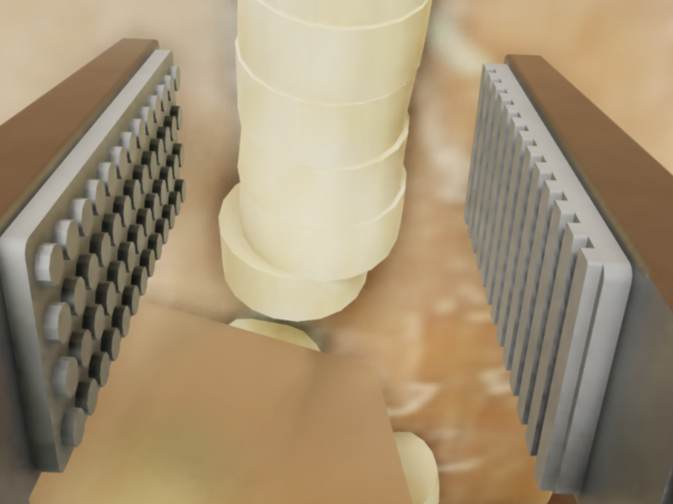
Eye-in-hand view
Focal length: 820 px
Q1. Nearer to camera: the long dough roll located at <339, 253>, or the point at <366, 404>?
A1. long dough roll located at <339, 253>

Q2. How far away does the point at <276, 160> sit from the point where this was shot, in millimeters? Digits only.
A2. 110

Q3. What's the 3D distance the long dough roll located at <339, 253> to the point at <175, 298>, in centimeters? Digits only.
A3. 5.5

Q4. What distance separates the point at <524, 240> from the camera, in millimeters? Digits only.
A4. 77

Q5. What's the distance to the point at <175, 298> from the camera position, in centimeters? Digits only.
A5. 16.4

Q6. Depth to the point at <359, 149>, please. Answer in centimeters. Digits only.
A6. 10.8

